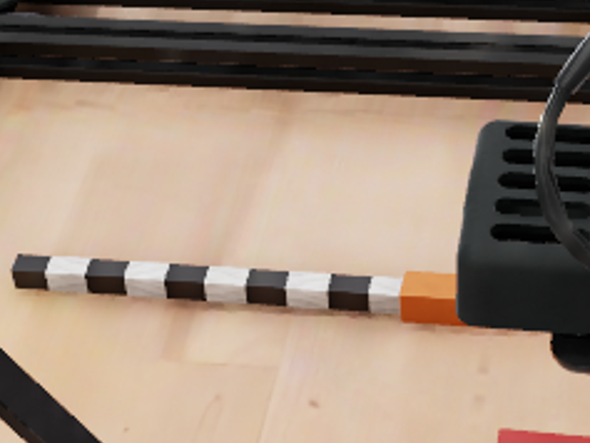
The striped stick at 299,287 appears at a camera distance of 71.6 centimeters.
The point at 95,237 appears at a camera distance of 76.4 centimeters.
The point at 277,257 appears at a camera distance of 74.7 centimeters.
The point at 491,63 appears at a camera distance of 79.7 centimeters.
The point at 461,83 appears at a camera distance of 81.1 centimeters.
